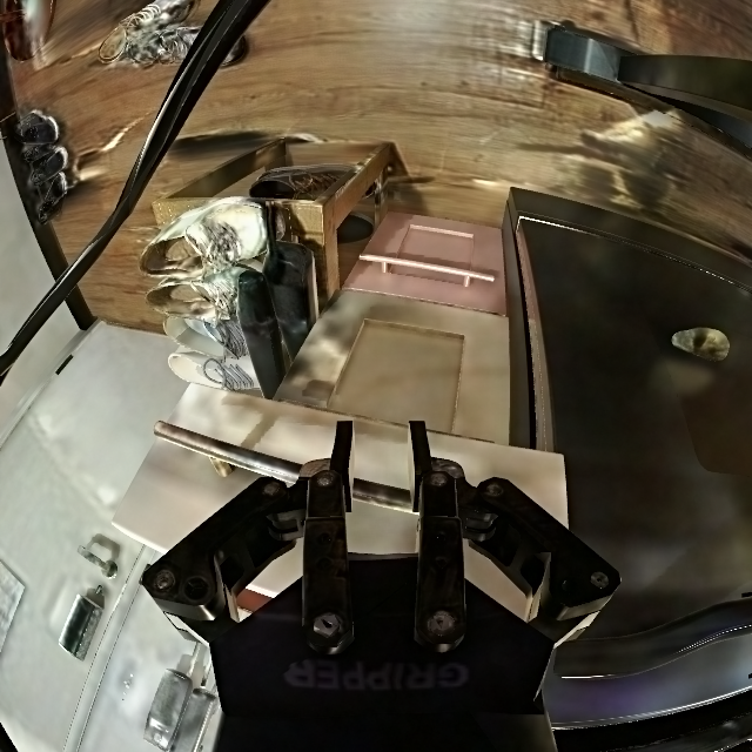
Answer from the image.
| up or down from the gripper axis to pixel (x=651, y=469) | down |
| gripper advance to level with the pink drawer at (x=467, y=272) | 38.6 cm |
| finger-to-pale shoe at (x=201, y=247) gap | 37.1 cm |
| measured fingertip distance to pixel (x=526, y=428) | 20.3 cm |
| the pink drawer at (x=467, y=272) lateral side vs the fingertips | right |
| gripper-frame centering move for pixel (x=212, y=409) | 10.6 cm to the left, 1.4 cm down |
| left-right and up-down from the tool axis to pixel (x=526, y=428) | 13.6 cm to the right, 7.9 cm down |
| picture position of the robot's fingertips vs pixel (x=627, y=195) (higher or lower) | lower |
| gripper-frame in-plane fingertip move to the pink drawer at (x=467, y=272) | 13.0 cm to the right, 2.1 cm up |
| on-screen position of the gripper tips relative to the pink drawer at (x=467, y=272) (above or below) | below |
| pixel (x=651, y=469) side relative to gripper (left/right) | right |
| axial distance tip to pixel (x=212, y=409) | 5.0 cm |
